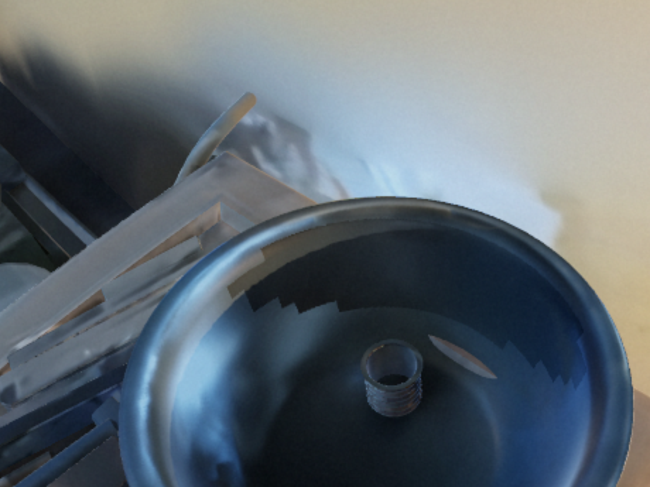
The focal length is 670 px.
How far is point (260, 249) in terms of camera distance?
313mm

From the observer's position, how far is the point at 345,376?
330mm

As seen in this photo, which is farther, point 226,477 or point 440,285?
point 440,285

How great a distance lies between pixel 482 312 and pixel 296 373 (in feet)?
0.320

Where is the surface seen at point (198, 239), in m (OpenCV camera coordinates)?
(-0.077, -0.003, 0.402)

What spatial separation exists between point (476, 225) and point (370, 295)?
69 mm

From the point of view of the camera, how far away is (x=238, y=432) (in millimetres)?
306

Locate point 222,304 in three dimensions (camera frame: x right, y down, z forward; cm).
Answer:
(-4.8, 2.8, 30.8)

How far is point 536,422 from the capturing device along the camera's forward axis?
0.283 m

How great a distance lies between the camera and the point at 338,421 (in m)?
0.311

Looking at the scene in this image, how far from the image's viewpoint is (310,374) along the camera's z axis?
33.1 centimetres

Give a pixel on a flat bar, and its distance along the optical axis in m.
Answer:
[67, 407], 0.313 m

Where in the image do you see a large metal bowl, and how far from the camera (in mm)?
(243,347), 322 mm

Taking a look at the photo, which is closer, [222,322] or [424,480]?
[424,480]

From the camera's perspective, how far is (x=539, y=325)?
0.289 meters

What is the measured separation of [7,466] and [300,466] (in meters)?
0.155

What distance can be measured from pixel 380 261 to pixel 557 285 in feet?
0.302

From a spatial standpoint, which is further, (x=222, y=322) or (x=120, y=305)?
(x=120, y=305)

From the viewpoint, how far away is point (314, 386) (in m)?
0.328
